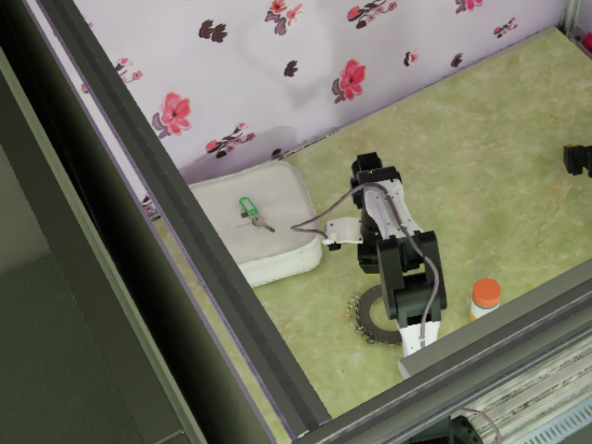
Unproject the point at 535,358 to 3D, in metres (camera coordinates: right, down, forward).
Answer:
(0.180, 0.103, 0.717)

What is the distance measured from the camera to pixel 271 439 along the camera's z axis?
70.0 centimetres

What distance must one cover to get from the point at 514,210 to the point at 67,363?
962 mm

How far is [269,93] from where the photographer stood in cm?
200.9

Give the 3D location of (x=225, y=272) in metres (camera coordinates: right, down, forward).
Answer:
(-0.056, 0.040, 0.760)

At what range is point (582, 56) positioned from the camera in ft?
7.357

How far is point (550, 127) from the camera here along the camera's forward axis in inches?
83.53

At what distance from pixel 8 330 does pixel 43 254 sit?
0.191 meters

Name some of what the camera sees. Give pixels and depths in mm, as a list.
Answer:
- grey ring [365, 325]: 1857 mm

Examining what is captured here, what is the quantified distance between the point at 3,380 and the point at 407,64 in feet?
3.603

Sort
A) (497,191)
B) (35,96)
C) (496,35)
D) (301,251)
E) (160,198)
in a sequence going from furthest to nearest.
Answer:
(35,96) → (496,35) → (497,191) → (301,251) → (160,198)

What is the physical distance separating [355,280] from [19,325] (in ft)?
2.236

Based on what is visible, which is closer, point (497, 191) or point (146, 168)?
point (146, 168)

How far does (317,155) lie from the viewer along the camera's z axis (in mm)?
2129

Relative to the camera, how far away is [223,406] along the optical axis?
3.019 ft

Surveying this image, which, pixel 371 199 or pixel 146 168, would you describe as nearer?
pixel 146 168

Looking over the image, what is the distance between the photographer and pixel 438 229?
78.13 inches

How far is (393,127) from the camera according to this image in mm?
2160
